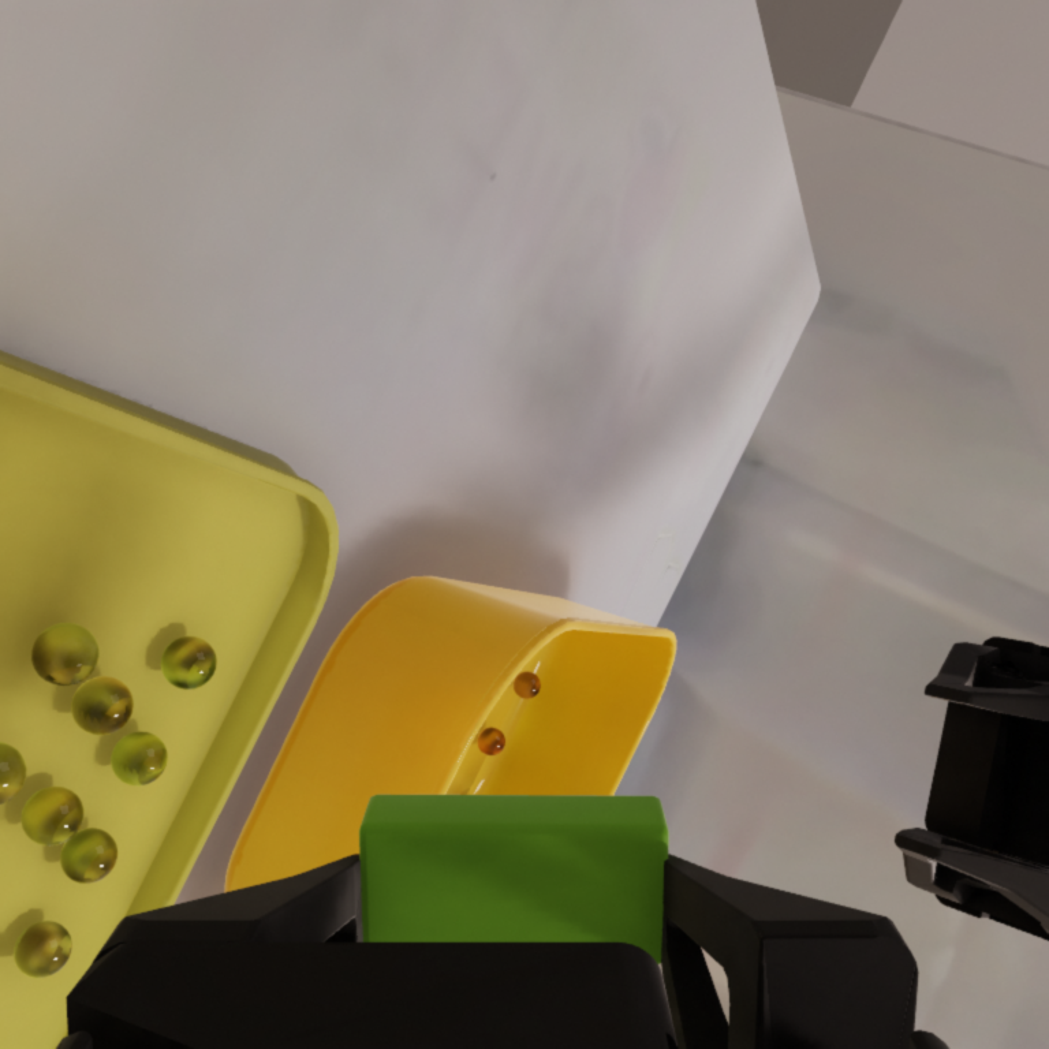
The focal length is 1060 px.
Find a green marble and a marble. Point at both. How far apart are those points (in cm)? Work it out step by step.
Green marble: pixel (183, 654), depth: about 25.3 cm
Marble: pixel (130, 764), depth: about 25.2 cm
Difference in the image plane: about 2.9 cm
Depth difference = 25.3 - 25.2 = 0.1 cm
Distance = sqrt(difference in the image plane^2 + depth difference^2) = sqrt(2.9^2 + 0.1^2) = 2.9 cm
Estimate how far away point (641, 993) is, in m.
0.122
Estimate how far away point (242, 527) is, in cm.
26.6
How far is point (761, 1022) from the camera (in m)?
0.135
